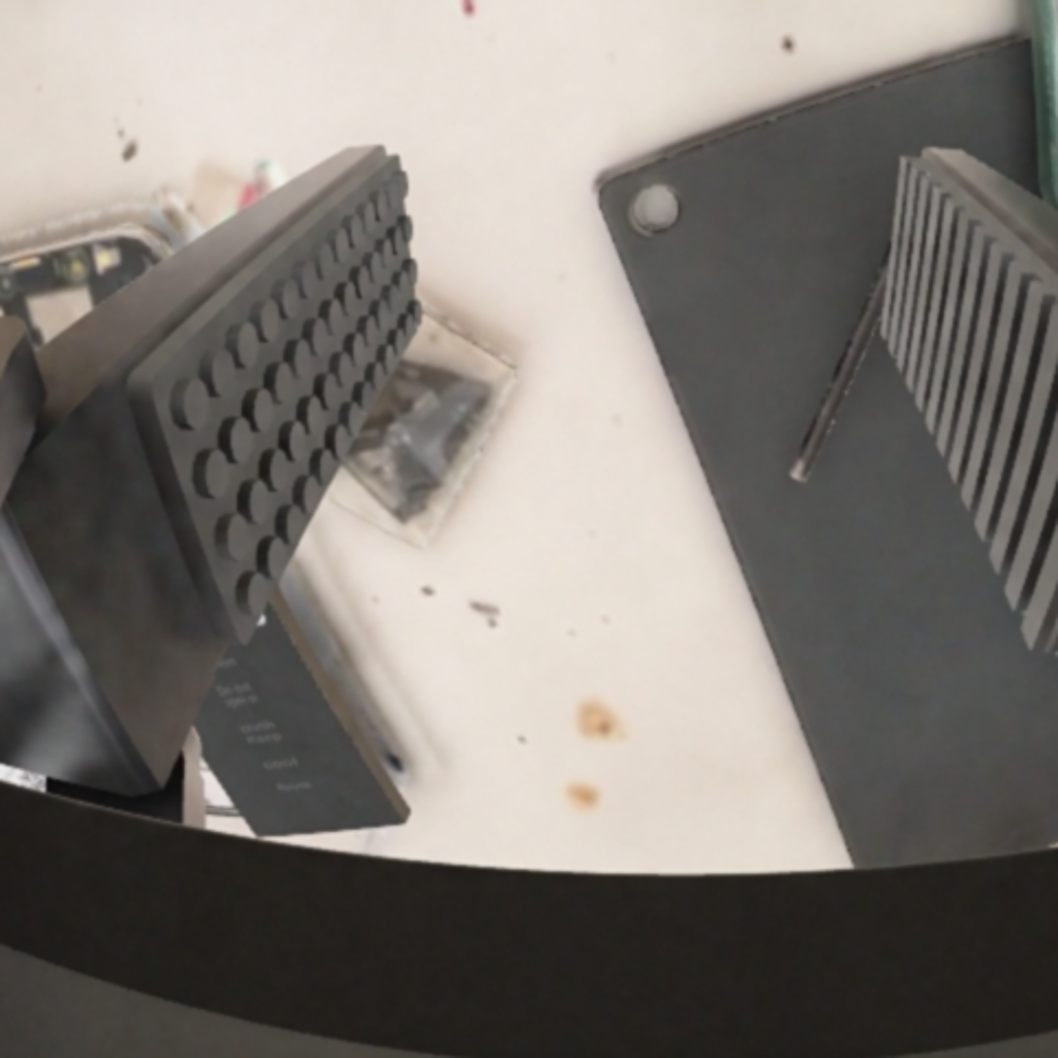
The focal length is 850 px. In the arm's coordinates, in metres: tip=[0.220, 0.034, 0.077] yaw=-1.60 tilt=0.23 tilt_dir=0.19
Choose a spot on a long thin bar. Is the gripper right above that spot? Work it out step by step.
Long thin bar: at (870, 310)
Going straight down, the gripper lands at: (671, 205)
Offset right in the image ≈ 0.036 m
Offset up in the image ≈ -0.017 m
Image right, in the arm's axes = (cos(yaw), sin(yaw)) = (cos(-1.60), sin(-1.60)) = (-0.029, -1.000)
Image up, in the arm's axes = (-sin(yaw), cos(yaw)) = (1.000, -0.029)
Move = offset right × image right + offset up × image up = 0.036 × (-0.029, -1.000) + (-0.017) × (1.000, -0.029) = (-0.018, -0.036) m
Goal = tip + move = (0.220, 0.034) + (-0.018, -0.036) = (0.202, -0.002) m
Length of the move = √((-0.018)² + (-0.036)²) = 0.040 m
Lined up (within 0.02 m)? 0.040 ≥ 0.02, so no
